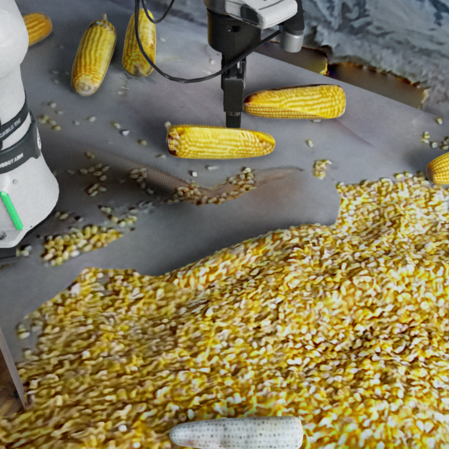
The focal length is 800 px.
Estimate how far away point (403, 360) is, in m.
0.917
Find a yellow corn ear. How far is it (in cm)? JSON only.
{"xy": [99, 35], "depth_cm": 138.8}
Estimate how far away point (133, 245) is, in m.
1.125
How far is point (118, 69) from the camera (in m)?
1.405
